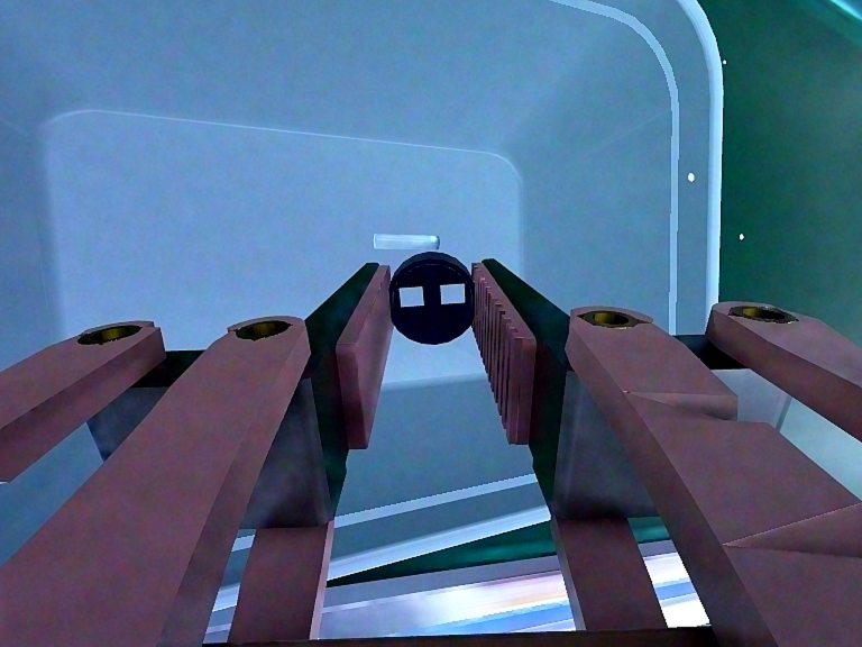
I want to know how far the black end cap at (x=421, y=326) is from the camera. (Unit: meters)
0.112 meters.
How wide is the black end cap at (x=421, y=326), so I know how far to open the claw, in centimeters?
I'd say 2.4 centimeters.
